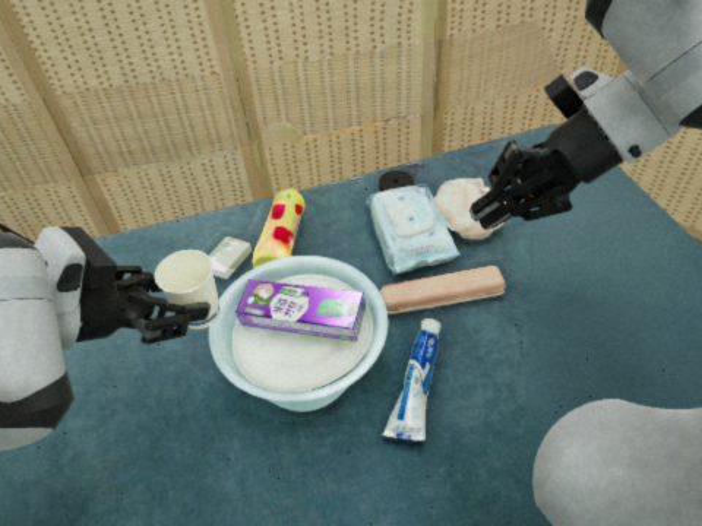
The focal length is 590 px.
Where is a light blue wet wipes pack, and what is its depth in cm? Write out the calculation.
Location: (401, 241)
Opposite edges: (377, 239), (441, 216)
Size in the image = sqrt((441 - 377)^2 + (239 - 216)^2) = 68 px
Real size ≈ 11.8 cm
Distance = focal length * real size / size in the image = 590 * 11.8 / 68 = 102.4 cm
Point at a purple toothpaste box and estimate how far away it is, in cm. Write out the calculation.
Location: (319, 314)
Opposite edges: (239, 301), (362, 317)
Size in the image = sqrt((362 - 239)^2 + (317 - 301)^2) = 124 px
Real size ≈ 17.9 cm
Distance = focal length * real size / size in the image = 590 * 17.9 / 124 = 85.2 cm
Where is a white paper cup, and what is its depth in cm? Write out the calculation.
Location: (183, 285)
Opposite edges: (171, 254), (218, 317)
Size in the image = sqrt((218 - 171)^2 + (317 - 254)^2) = 79 px
Real size ≈ 10.1 cm
Distance = focal length * real size / size in the image = 590 * 10.1 / 79 = 75.4 cm
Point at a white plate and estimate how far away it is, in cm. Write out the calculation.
Location: (282, 352)
Opposite edges: (234, 359), (369, 344)
Size in the image = sqrt((369 - 234)^2 + (359 - 344)^2) = 136 px
Real size ≈ 19.3 cm
Distance = focal length * real size / size in the image = 590 * 19.3 / 136 = 83.7 cm
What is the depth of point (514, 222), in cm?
105.7
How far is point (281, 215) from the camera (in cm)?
104.1
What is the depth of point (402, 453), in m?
0.784
